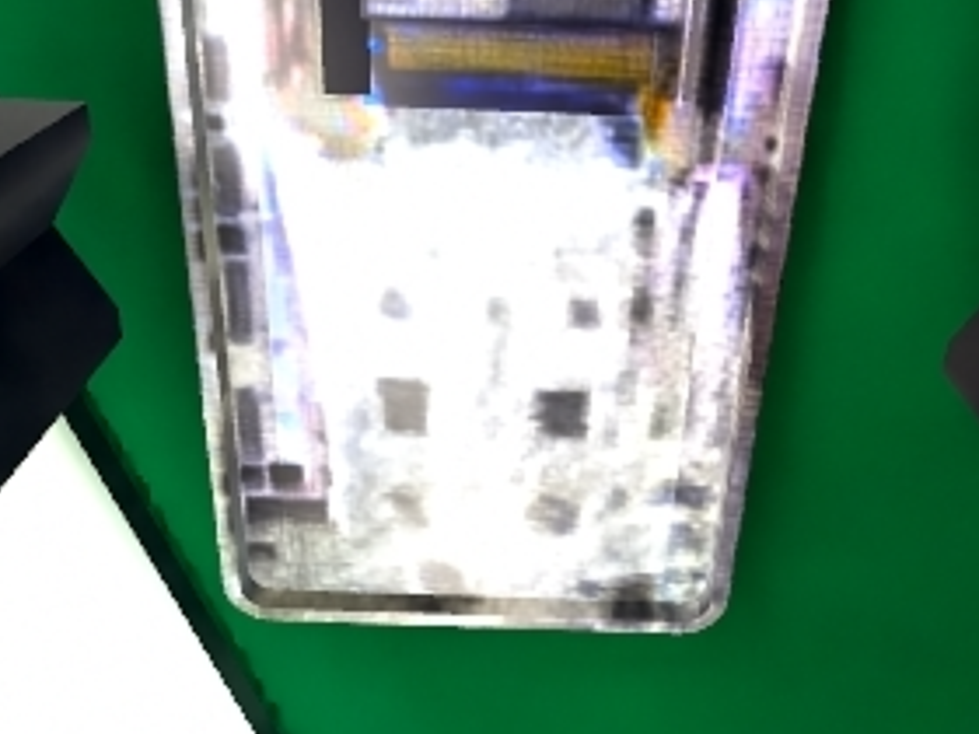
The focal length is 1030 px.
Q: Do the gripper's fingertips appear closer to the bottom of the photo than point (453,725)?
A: no
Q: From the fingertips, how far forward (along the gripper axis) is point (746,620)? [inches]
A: about 0.3 in
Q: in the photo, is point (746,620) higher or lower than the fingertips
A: lower
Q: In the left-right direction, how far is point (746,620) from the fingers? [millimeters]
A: right: 28 mm
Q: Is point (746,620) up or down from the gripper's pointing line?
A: down
